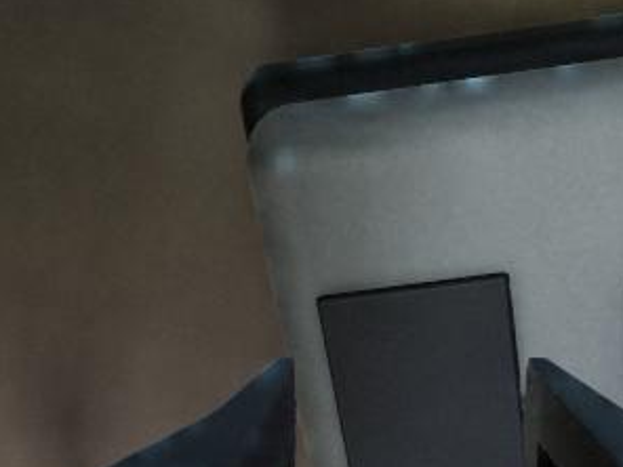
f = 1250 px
A string stretched from the surface at [483, 303] to the surface at [314, 421] would measure 18.1 centimeters.
The distance from the surface at [331, 461] to the surface at [327, 221] is 22.8 centimeters.
The surface at [314, 421] appears at a camera distance of 103.3 centimeters.
From the viewpoint of this photo, the surface at [483, 303] is 95.8 centimeters away.
